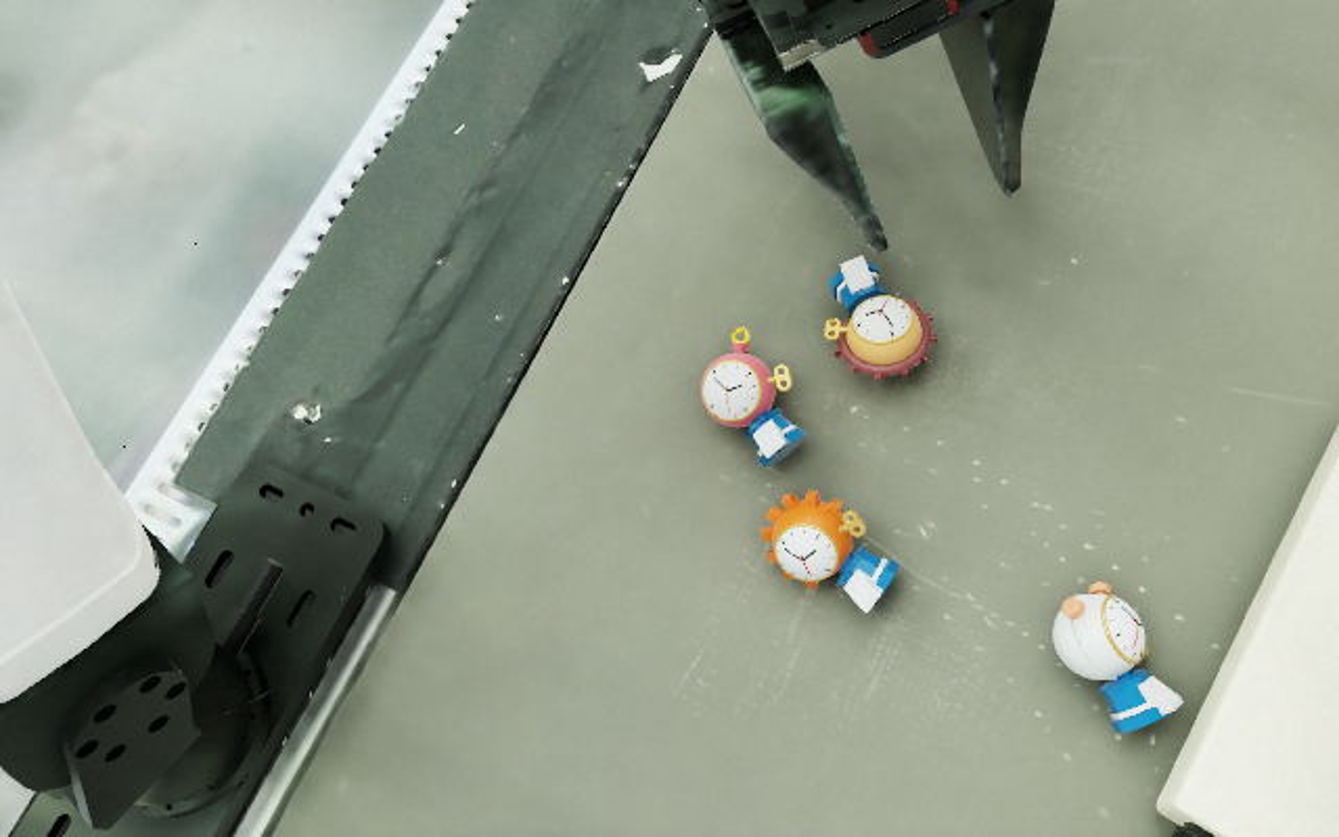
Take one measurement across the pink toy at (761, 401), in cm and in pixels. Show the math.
True size: about 4.6 cm
Edges: (717, 359), (802, 441)
Size in pixels = sqrt((802 - 717)^2 + (441 - 359)^2) = 118 px
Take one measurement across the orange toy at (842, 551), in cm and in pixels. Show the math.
True size: about 4.9 cm
Edges: (772, 522), (895, 573)
Size in pixels = sqrt((895 - 772)^2 + (573 - 522)^2) = 133 px
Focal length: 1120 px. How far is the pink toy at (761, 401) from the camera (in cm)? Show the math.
Distance = focal length * true size / size in pixels = 1120 * 4.6 / 118 = 43.7 cm
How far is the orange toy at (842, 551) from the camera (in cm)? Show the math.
Distance = focal length * true size / size in pixels = 1120 * 4.9 / 133 = 41.3 cm
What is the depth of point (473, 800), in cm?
41.7
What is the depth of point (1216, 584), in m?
0.412
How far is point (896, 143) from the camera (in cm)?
49.8
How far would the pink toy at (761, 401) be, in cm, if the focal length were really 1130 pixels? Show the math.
Distance = focal length * true size / size in pixels = 1130 * 4.6 / 118 = 44.1 cm
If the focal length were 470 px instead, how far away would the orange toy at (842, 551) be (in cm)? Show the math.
Distance = focal length * true size / size in pixels = 470 * 4.9 / 133 = 17.3 cm
